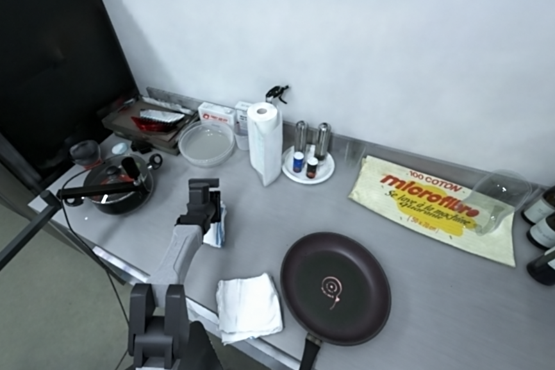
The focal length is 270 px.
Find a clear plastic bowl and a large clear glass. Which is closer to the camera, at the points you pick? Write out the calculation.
Clear plastic bowl: at (216, 136), depth ≈ 132.4 cm
Large clear glass: at (482, 201), depth ≈ 85.4 cm
Compare the depths: 85.4 < 132.4
Closer: large clear glass
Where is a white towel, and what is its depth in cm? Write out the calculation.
Position in the image: (250, 304)
Edge pixels: (218, 313), (279, 302)
Span in the image = sqrt((279 - 218)^2 + (313 - 302)^2) = 62 px
Actual span ≈ 18.0 cm
Depth = focal length * actual span / span in the image = 270 * 18.0 / 62 = 78.4 cm
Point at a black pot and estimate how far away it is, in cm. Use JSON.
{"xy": [127, 206], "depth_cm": 102.9}
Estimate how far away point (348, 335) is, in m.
0.740
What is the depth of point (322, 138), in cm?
106.2
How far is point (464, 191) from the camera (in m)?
1.032
